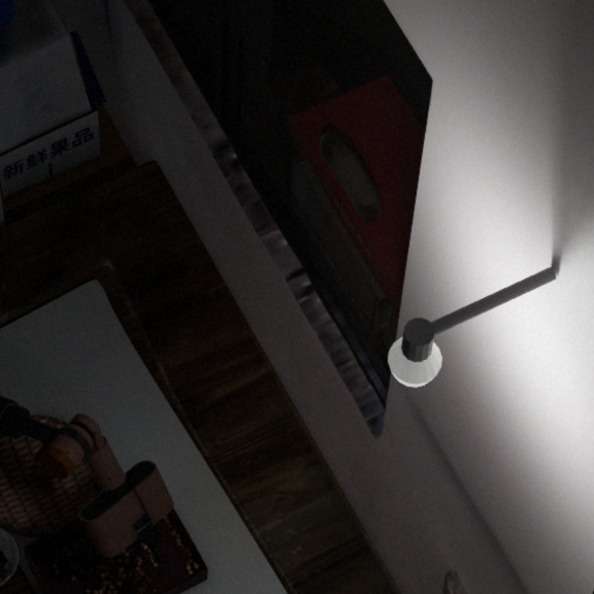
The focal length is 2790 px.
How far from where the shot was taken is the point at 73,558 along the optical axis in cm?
464.2

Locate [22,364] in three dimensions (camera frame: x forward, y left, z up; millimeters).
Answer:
(4779, 471, -116)

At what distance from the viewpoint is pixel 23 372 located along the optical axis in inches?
187.90

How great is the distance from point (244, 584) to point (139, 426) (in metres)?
0.335

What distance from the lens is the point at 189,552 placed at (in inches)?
183.17

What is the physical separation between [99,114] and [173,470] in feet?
2.491

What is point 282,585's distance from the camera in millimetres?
4632

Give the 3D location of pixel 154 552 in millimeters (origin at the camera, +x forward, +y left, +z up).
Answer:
(4461, 228, -408)

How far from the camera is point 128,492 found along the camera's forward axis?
436.7 cm

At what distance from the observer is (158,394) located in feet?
15.659

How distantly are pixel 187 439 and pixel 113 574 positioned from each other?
27.4 cm

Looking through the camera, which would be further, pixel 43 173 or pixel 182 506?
pixel 43 173

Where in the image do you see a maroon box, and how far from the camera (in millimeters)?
[43,562], 4637 millimeters

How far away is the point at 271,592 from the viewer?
462.6 cm

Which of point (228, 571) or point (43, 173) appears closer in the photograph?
point (228, 571)

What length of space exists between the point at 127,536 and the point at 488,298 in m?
1.334

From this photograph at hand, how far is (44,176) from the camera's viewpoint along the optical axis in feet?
16.556
